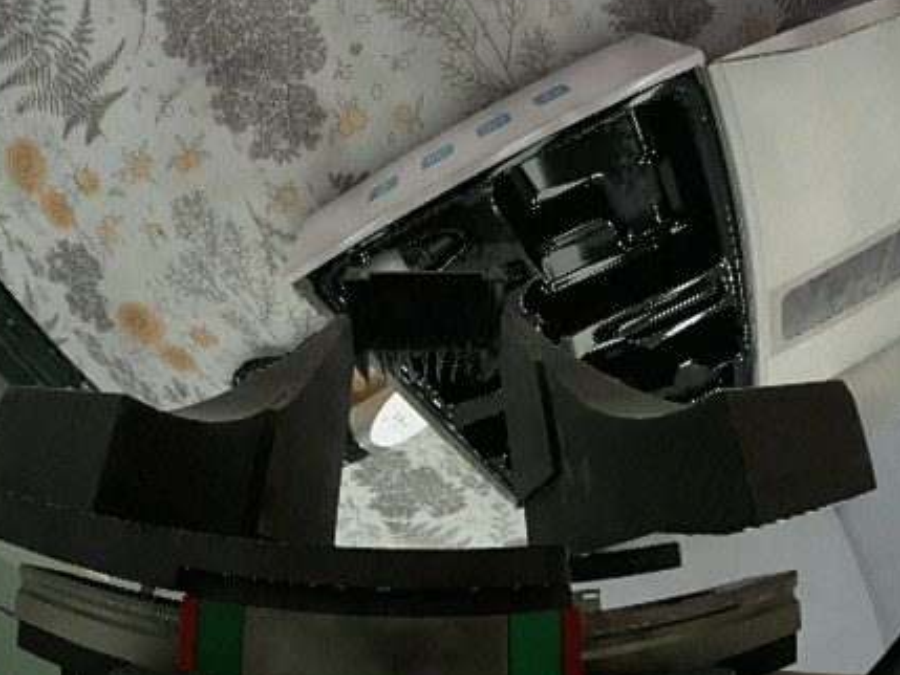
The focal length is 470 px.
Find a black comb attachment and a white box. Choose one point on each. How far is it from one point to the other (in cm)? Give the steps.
Black comb attachment: pixel (380, 325), depth ≈ 14.3 cm
White box: pixel (869, 112), depth ≈ 12.6 cm
Gap in the image plane ≈ 25.4 cm
Depth gap = 14.3 - 12.6 = 1.7 cm
Straight-line distance = sqrt(gap in the image plane^2 + depth gap^2) = sqrt(25.4^2 + 1.7^2) = 25.5 cm
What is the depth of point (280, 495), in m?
0.076
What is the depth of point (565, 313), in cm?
25.0
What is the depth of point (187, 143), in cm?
22.5
